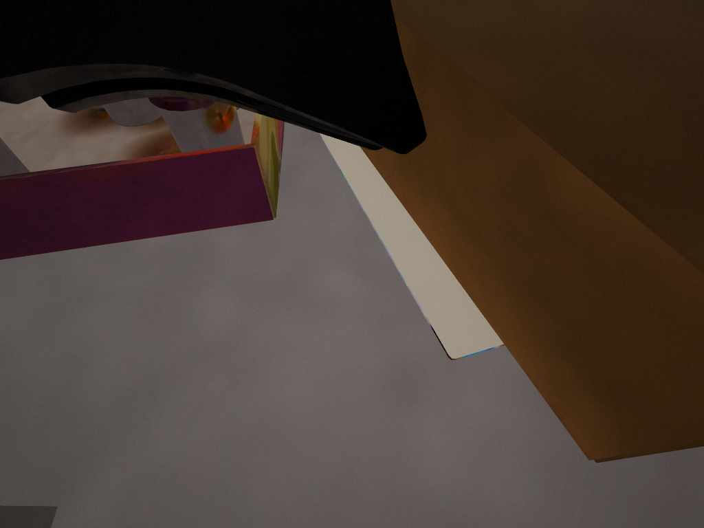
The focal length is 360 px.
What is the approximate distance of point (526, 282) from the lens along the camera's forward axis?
11.2 cm

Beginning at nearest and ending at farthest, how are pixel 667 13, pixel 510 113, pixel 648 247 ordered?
pixel 648 247 → pixel 510 113 → pixel 667 13

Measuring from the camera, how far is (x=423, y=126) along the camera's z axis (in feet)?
0.421

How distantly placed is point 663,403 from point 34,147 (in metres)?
0.348

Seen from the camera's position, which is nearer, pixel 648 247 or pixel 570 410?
pixel 648 247

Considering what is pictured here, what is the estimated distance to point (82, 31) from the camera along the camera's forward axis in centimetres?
7.6

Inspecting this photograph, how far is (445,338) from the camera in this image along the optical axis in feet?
0.485

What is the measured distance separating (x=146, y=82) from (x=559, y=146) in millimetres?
125

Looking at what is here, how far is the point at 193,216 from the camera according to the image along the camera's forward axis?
196mm

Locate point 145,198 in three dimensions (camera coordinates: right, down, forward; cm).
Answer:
(-10.4, -3.3, 18.0)

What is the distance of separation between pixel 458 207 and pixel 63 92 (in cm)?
13.5

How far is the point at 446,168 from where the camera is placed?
0.428ft

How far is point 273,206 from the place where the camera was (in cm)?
20.7

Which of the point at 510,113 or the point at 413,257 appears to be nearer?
the point at 510,113

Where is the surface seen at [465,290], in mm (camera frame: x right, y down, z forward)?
(49, 11, 154)

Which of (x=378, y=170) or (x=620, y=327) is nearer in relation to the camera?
(x=620, y=327)

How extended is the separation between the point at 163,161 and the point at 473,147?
0.136 metres

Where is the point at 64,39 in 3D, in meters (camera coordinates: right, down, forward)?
(-0.060, -0.047, 0.075)

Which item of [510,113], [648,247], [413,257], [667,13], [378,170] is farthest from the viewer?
[378,170]

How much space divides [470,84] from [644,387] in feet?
0.292

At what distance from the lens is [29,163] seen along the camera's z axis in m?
0.235

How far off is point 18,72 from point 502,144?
0.372 ft

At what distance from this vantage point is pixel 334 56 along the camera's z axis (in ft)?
0.341
